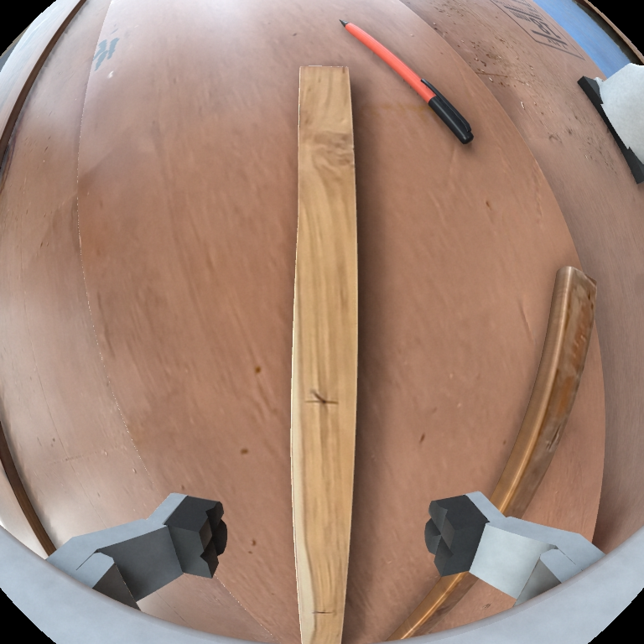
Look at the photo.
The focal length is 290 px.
What depth does the camera see the hammer near (532, 458) at?
a. 1.2 in b. 0.6 in c. 2.3 in d. 4.5 in
Answer:
d. 4.5 in
How far from the hammer near (532, 458) is the writing implement near (433, 96)?
a. 18.4 in b. 8.5 in c. 85.1 in d. 39.5 in
Answer:
b. 8.5 in
Please verify whether the lens is less than 9 in from the spot at (294, 489).
a. Yes b. No
Answer:
a. Yes
What's the camera's distance to the light wooden strip near (329, 156)?
a. 9.2 in b. 4.9 in c. 1.4 in d. 2.6 in
Answer:
b. 4.9 in
